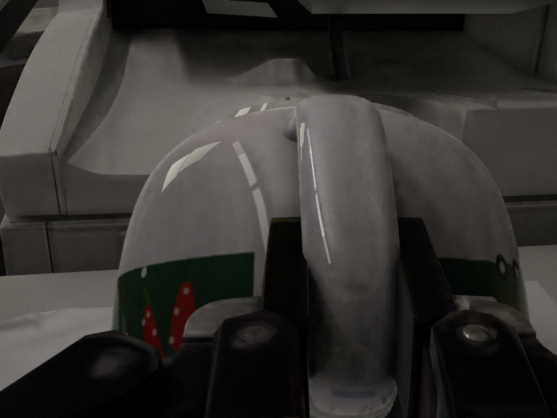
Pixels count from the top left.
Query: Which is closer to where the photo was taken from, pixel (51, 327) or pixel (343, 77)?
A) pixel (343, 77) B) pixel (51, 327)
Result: B) pixel (51, 327)
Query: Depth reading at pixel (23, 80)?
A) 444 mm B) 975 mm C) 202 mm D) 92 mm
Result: A) 444 mm
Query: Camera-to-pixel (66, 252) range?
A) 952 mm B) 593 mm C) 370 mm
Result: C) 370 mm
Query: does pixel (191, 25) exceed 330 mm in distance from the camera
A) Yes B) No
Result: A) Yes
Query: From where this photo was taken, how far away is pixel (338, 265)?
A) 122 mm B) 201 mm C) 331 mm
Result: A) 122 mm
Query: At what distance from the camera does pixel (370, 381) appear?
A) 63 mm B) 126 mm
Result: B) 126 mm
